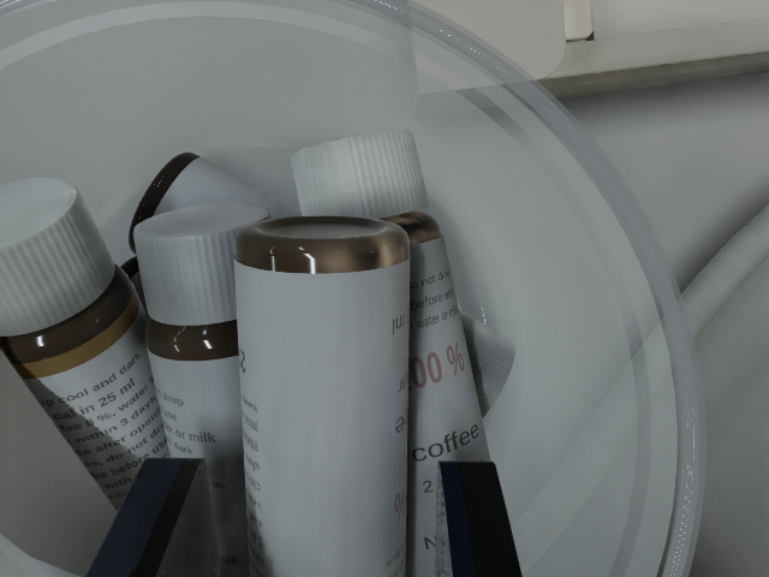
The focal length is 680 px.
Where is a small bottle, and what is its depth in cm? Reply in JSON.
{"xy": [343, 269], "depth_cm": 8.2}
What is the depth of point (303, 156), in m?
0.108
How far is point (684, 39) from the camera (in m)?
0.127
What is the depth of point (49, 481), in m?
0.100
